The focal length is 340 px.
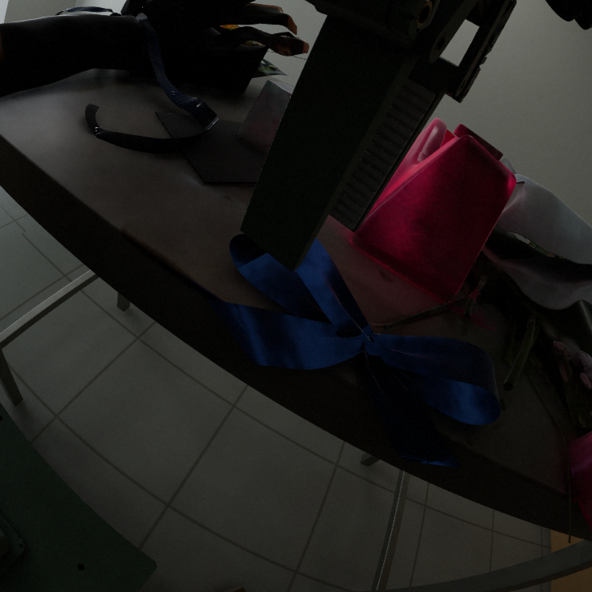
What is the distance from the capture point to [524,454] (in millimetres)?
132

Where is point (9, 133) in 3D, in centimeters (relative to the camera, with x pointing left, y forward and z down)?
(17.0, 13.6, -9.2)

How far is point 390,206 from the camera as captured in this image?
7.30 inches

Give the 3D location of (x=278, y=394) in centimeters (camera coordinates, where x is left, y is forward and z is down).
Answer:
(0.8, 14.3, 4.2)

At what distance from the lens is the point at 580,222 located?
198 mm

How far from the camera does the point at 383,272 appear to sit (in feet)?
0.64

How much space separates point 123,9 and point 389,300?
39.5 cm

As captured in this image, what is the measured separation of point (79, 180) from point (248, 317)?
0.358 feet

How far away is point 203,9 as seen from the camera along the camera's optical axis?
25.5 cm

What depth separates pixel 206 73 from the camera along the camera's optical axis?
321 millimetres

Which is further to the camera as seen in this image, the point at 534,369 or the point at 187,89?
the point at 187,89

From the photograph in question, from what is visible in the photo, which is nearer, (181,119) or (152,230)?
(152,230)

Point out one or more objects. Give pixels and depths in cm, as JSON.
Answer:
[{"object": "bouquet", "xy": [20, 48], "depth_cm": 14.0}, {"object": "blue ribbon", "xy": [392, 391], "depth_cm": 12.5}]

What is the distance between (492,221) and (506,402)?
0.340 ft

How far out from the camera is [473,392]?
0.14 metres

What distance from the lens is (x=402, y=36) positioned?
5.2cm

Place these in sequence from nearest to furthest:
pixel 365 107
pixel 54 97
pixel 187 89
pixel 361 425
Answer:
pixel 365 107 < pixel 361 425 < pixel 54 97 < pixel 187 89

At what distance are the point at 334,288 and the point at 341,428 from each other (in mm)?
61
